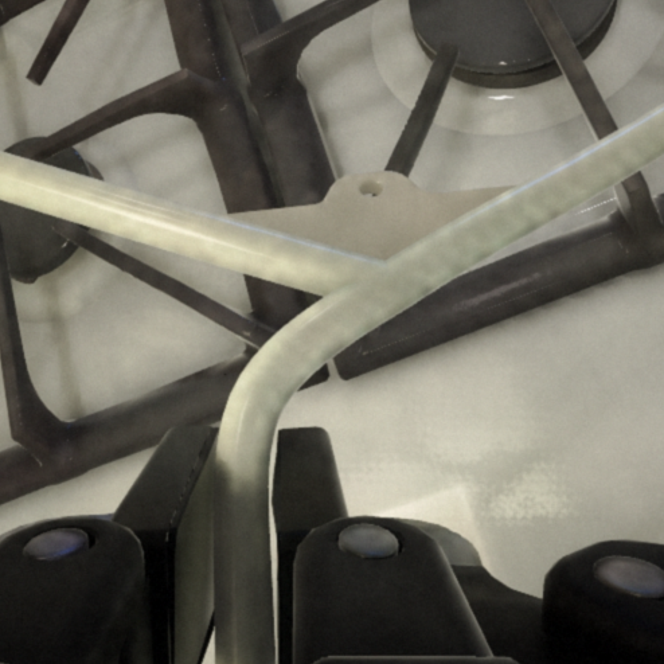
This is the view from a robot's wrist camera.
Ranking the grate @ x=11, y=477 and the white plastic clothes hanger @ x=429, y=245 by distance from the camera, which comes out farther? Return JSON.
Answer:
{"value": "grate"}
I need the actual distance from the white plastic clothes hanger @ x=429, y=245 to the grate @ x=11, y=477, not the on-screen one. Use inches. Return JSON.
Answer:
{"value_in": 9.4}
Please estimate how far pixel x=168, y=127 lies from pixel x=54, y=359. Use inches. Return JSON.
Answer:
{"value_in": 4.8}
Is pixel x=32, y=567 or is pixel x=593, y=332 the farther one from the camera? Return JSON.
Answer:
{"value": "pixel x=593, y=332"}
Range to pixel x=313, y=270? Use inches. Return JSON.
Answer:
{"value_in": 3.9}
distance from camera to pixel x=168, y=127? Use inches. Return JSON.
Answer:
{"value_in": 13.3}
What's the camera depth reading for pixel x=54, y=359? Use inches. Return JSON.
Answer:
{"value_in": 12.6}
